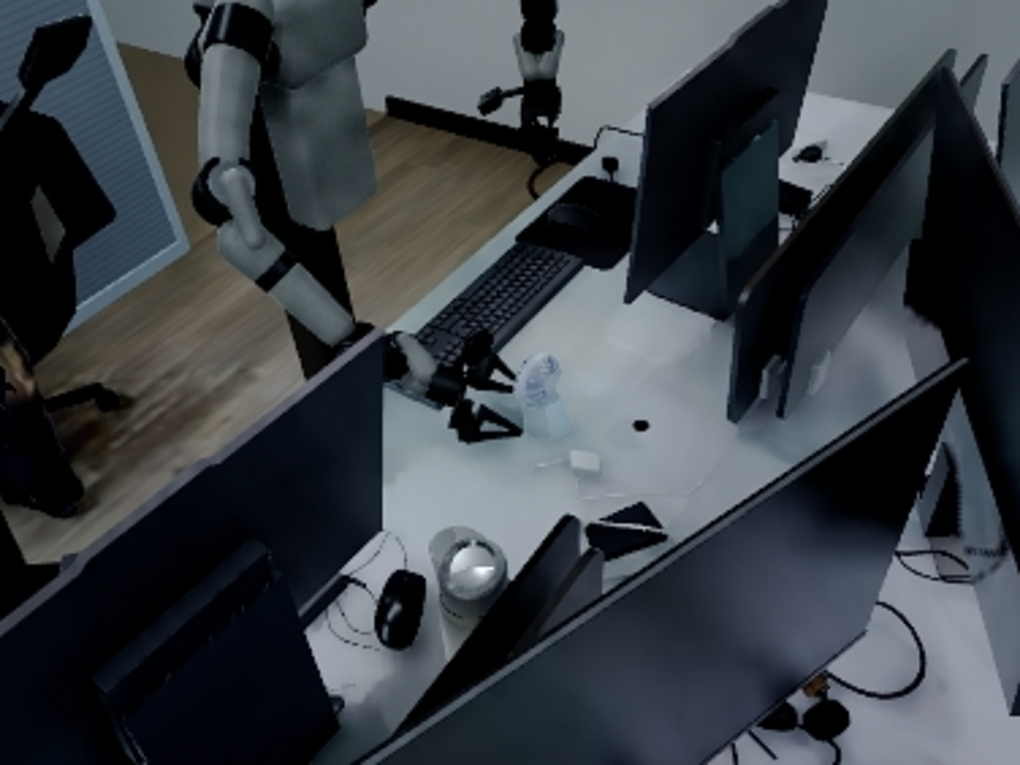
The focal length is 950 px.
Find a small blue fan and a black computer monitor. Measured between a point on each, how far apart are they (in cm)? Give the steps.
Small blue fan: pixel (546, 402), depth: about 135.2 cm
Black computer monitor: pixel (698, 142), depth: about 134.1 cm
Gap across the image: about 42.7 cm
Depth gap = 135.2 - 134.1 = 1.1 cm
Distance = sqrt(gap across the image^2 + depth gap^2) = sqrt(42.7^2 + 1.1^2) = 42.7 cm
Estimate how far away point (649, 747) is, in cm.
81.3
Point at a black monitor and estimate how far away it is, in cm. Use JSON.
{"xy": [188, 603], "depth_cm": 84.1}
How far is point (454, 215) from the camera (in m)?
3.270
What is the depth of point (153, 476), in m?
2.496
